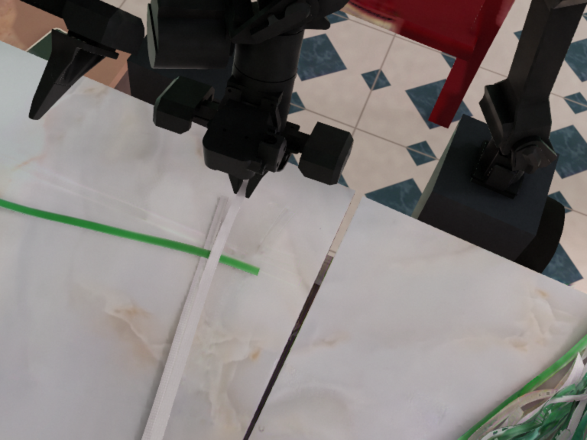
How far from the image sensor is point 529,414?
2.477ft

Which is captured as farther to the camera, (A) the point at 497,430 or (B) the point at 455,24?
(B) the point at 455,24

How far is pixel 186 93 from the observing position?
2.278ft

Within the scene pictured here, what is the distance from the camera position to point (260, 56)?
0.615 metres

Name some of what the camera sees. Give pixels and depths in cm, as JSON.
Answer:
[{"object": "light green strip", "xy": [585, 341], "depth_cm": 81.7}, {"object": "white strip", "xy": [227, 228], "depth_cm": 72.8}]

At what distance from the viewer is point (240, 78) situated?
639mm

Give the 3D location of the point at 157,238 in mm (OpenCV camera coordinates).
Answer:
(-153, 21, 827)

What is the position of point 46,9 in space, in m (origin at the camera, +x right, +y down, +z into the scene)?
(-0.181, -0.155, 0.541)

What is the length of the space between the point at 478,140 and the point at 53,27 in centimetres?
79.9

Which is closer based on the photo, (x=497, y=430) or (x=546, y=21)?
(x=546, y=21)

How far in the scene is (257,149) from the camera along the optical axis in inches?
24.57

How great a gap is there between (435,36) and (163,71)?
632mm

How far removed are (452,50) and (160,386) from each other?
36.41 inches

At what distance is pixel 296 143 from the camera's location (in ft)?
2.263

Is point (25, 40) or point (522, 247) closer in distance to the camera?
point (522, 247)

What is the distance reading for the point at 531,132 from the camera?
2.615ft

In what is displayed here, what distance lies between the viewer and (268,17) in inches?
21.89

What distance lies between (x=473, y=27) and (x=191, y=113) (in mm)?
863
